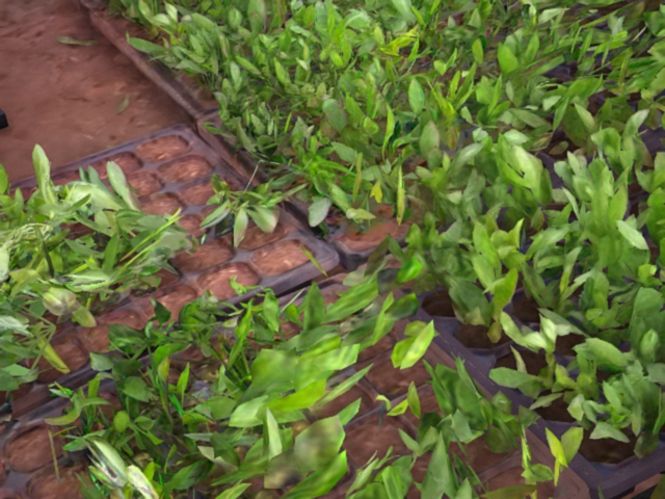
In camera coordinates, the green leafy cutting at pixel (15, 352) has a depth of 98.2 cm.
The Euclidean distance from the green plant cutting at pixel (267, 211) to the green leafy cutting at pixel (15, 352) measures 22.6 cm.
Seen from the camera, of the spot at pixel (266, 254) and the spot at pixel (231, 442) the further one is the spot at pixel (266, 254).
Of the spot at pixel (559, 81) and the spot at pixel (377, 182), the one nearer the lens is the spot at pixel (377, 182).
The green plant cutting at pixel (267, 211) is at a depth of 112.1 cm.
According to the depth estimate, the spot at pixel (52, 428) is 98.1 cm from the camera.
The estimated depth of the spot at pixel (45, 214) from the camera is 106.6 cm.
